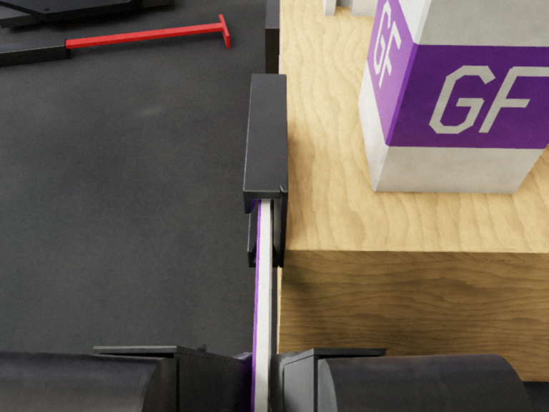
Roughly how far is the red stick @ x=36, y=49 from the gf card @ x=264, y=316 in the actual scene? Report lengths in cm. Round it. Answer in a sentence.
=> My estimate is 43cm.
Roughly how far is the surface at x=290, y=282 from the surface at x=383, y=75 in the actual scene? Report lengths in cm. Round it. Answer in a sentence.
=> My estimate is 8cm.
Roughly how far is the surface at x=412, y=136 from the surface at x=471, y=182 in the actual scene? Report lengths in cm. Round it. Answer in a sentence.
=> My estimate is 3cm.
Roughly how far is the surface at x=238, y=224 from the surface at x=14, y=173 in the actual scene? Report lengths in cm. Round it. Answer in a sentence.
=> My estimate is 18cm.
Need to know the nearer one: the gf card @ x=264, y=316 or the red stick @ x=36, y=49. Tell me briefly.
=> the gf card
